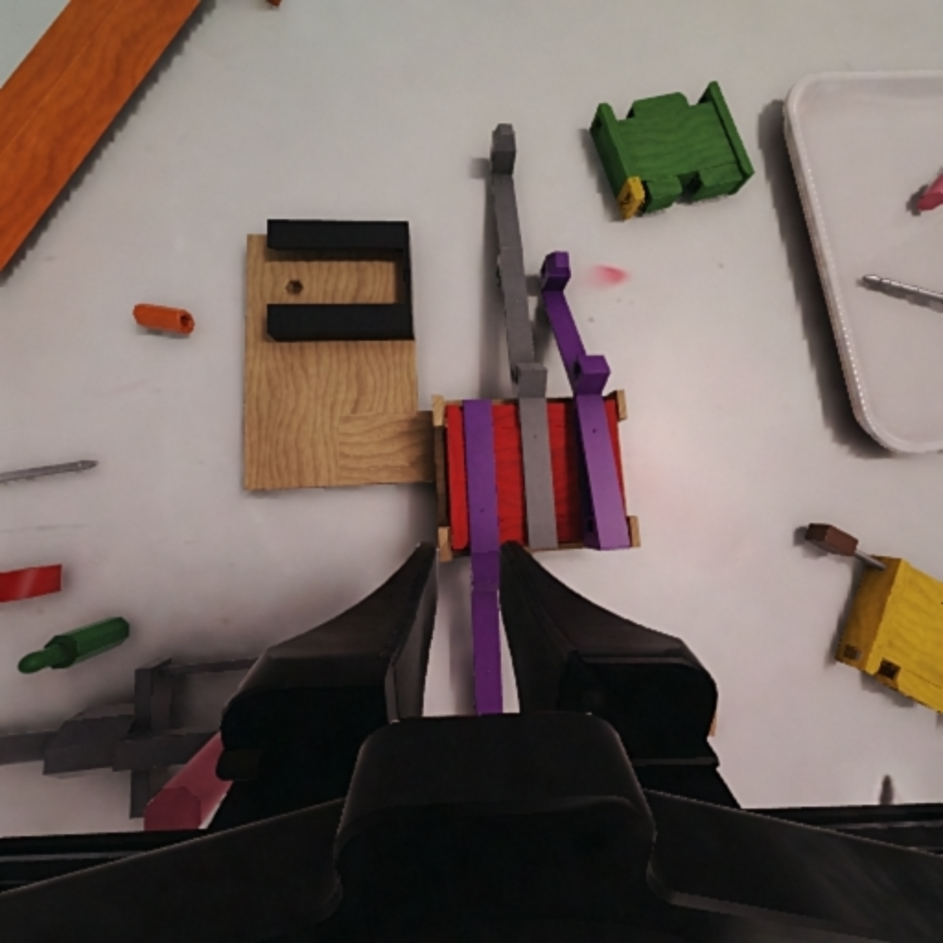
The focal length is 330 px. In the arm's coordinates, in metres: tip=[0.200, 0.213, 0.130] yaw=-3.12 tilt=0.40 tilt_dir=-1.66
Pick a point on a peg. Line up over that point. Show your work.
Peg: at (107, 638)
Spot straight below the gripper: (463, 549)
Gap right in the picture ≈ -0.169 m
Gap up in the picture ≈ -0.040 m
Picture right, in the arm's axes = (cos(yaw), sin(yaw)) = (cos(-3.12), sin(-3.12)) = (-1.000, -0.022)
Picture up, in the arm's axes = (-sin(yaw), cos(yaw)) = (0.022, -1.000)
Move = gap right × picture right + gap up × picture up = -0.169 × (-1.000, -0.022) + (-0.040) × (0.022, -1.000) = (0.168, 0.044) m
Target = tip + move = (0.200, 0.213) + (0.168, 0.044) = (0.368, 0.257) m
Length of the move = √(0.168² + 0.044²) = 0.174 m
Lined up already (within 0.02 m)? 0.174 ≥ 0.02, so no
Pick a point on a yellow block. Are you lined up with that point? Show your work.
Yellow block: at (899, 656)
Spot straight below the gripper: (463, 549)
Gap right in the picture ≈ 0.246 m
Gap up in the picture ≈ -0.066 m
Picture right, in the arm's axes = (cos(yaw), sin(yaw)) = (cos(-3.12), sin(-3.12)) = (-1.000, -0.022)
Picture up, in the arm's axes = (-sin(yaw), cos(yaw)) = (0.022, -1.000)
Move = gap right × picture right + gap up × picture up = 0.246 × (-1.000, -0.022) + (-0.066) × (0.022, -1.000) = (-0.247, 0.061) m
Target = tip + move = (0.200, 0.213) + (-0.247, 0.061) = (-0.047, 0.274) m
Length of the move = √((-0.247)² + 0.061²) = 0.254 m
Lined up (within 0.02 m)? 0.254 ≥ 0.02, so no
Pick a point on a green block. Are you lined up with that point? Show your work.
Green block: at (630, 148)
Spot straight below the gripper: (463, 549)
Gap right in the picture ≈ 0.107 m
Gap up in the picture ≈ 0.241 m
Picture right, in the arm's axes = (cos(yaw), sin(yaw)) = (cos(-3.12), sin(-3.12)) = (-1.000, -0.022)
Picture up, in the arm's axes = (-sin(yaw), cos(yaw)) = (0.022, -1.000)
Move = gap right × picture right + gap up × picture up = 0.107 × (-1.000, -0.022) + 0.241 × (0.022, -1.000) = (-0.102, -0.243) m
Target = tip + move = (0.200, 0.213) + (-0.102, -0.243) = (0.098, -0.030) m
Length of the move = √((-0.102)² + (-0.243)²) = 0.264 m
Lined up (within 0.02 m)? 0.264 ≥ 0.02, so no
